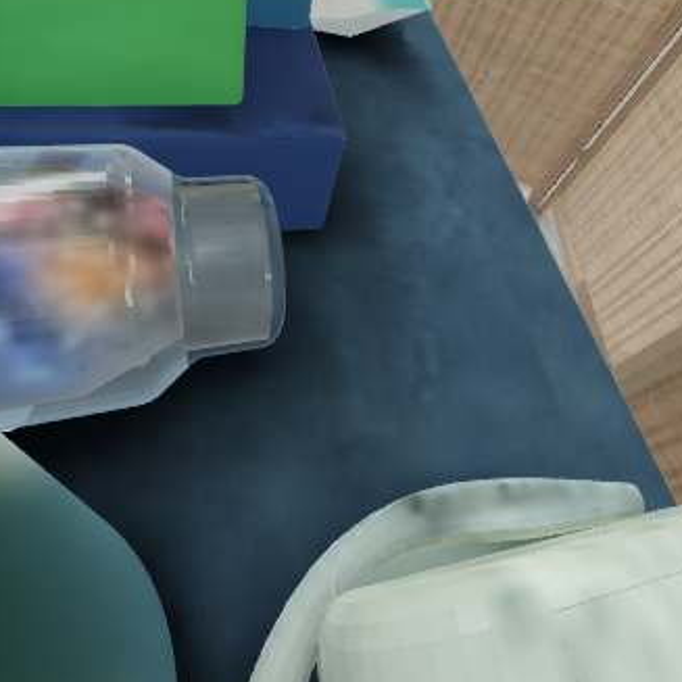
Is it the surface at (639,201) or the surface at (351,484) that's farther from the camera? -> surface at (639,201)
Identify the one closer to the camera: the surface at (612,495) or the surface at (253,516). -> surface at (612,495)
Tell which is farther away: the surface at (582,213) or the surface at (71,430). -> surface at (582,213)
